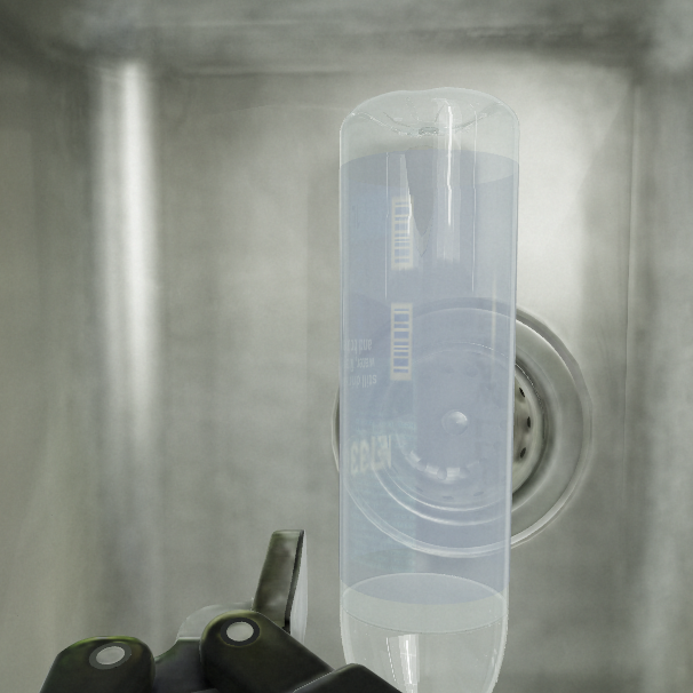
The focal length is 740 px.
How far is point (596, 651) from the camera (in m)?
0.35
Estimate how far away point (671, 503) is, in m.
0.33
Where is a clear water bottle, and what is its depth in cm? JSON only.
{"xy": [436, 485], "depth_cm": 27.2}
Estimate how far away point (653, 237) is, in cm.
32.8
